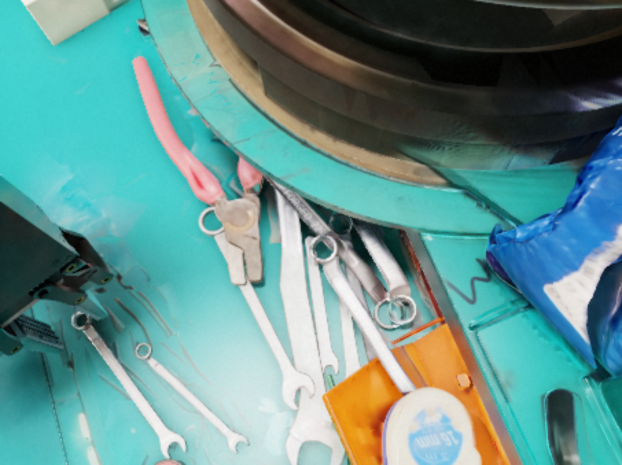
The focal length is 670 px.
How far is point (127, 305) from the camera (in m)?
0.529
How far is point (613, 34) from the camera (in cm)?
35.8
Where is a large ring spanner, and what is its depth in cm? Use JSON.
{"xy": [372, 281], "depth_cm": 51.9}
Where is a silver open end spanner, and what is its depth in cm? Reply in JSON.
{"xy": [293, 283], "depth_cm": 52.8}
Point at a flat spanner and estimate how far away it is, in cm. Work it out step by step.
Position in the image: (326, 358)
Edges: (305, 238), (331, 366)
Size in the image = √((331 − 305)² + (366 − 238)²) = 131 px
Physical size ≈ 10.3 cm
Distance from the camera = focal length × physical size / size in the image = 670 × 10.3 / 131 = 52.7 cm
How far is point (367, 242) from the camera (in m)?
0.539
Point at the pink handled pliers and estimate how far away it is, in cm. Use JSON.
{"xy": [249, 240], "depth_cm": 52.9}
